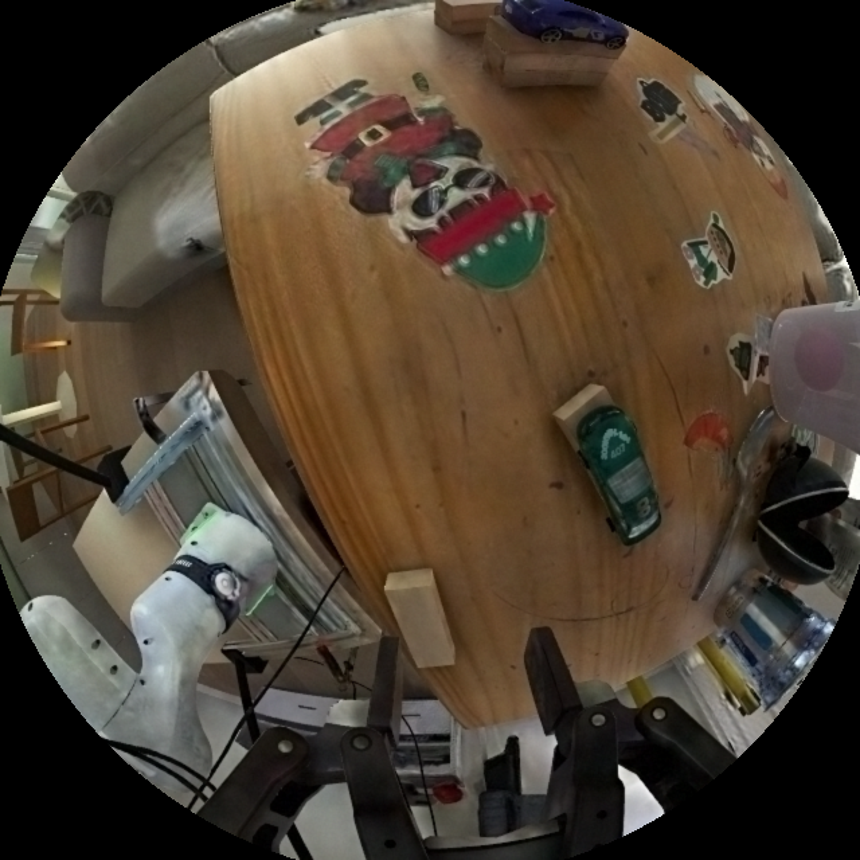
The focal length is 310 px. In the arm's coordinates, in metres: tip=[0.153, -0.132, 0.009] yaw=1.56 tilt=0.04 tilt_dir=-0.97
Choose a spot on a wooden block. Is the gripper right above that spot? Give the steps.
Wooden block: at (409, 589)
Where the gripper would land: (459, 557)
Error right in the image ~ -0.026 m
Error up in the image ~ -0.010 m
Image right, in the arm's axes = (cos(yaw), sin(yaw)) = (cos(1.56), sin(1.56)) = (0.011, 1.000)
Image up, in the arm's axes = (-sin(yaw), cos(yaw)) = (-1.000, 0.011)
Move = error right * image right + error up * image up = -0.026 * (0.011, 1.000) + (-0.010) * (-1.000, 0.011) = (0.010, -0.026) m
Target = tip + move = (0.153, -0.132) + (0.010, -0.026) = (0.163, -0.158) m
Length of the move = sqrt(0.010**2 + (-0.026)**2) = 0.028 m
Lined up (within 0.02 m)? 0.028 >= 0.02, so no
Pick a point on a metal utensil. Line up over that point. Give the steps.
Metal utensil: at (751, 445)
Where the gripper would land: (459, 557)
Error right in the image ~ 0.208 m
Error up in the image ~ 0.059 m
Image right, in the arm's axes = (cos(yaw), sin(yaw)) = (cos(1.56), sin(1.56)) = (0.011, 1.000)
Image up, in the arm's axes = (-sin(yaw), cos(yaw)) = (-1.000, 0.011)
Move = error right * image right + error up * image up = 0.208 * (0.011, 1.000) + 0.059 * (-1.000, 0.011) = (-0.057, 0.209) m
Target = tip + move = (0.153, -0.132) + (-0.057, 0.209) = (0.096, 0.077) m
Length of the move = sqrt((-0.057)**2 + 0.209**2) = 0.217 m
Lined up already (within 0.02 m)? 0.217 >= 0.02, so no
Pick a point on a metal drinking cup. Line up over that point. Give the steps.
Metal drinking cup: at (741, 591)
Where the gripper would land: (459, 557)
Error right in the image ~ 0.261 m
Error up in the image ~ -0.074 m
Image right, in the arm's axes = (cos(yaw), sin(yaw)) = (cos(1.56), sin(1.56)) = (0.011, 1.000)
Image up, in the arm's axes = (-sin(yaw), cos(yaw)) = (-1.000, 0.011)
Move = error right * image right + error up * image up = 0.261 * (0.011, 1.000) + (-0.074) * (-1.000, 0.011) = (0.077, 0.260) m
Target = tip + move = (0.153, -0.132) + (0.077, 0.260) = (0.230, 0.128) m
Length of the move = sqrt(0.077**2 + 0.260**2) = 0.271 m
Lined up already (within 0.02 m)? 0.271 >= 0.02, so no
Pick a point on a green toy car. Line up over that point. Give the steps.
Green toy car: at (624, 497)
Where the gripper would land: (459, 557)
Error right in the image ~ 0.065 m
Error up in the image ~ 0.048 m
Image right, in the arm's axes = (cos(yaw), sin(yaw)) = (cos(1.56), sin(1.56)) = (0.011, 1.000)
Image up, in the arm's axes = (-sin(yaw), cos(yaw)) = (-1.000, 0.011)
Move = error right * image right + error up * image up = 0.065 * (0.011, 1.000) + 0.048 * (-1.000, 0.011) = (-0.047, 0.066) m
Target = tip + move = (0.153, -0.132) + (-0.047, 0.066) = (0.106, -0.066) m
Length of the move = sqrt((-0.047)**2 + 0.066**2) = 0.081 m
Lined up already (within 0.02 m)? 0.081 >= 0.02, so no
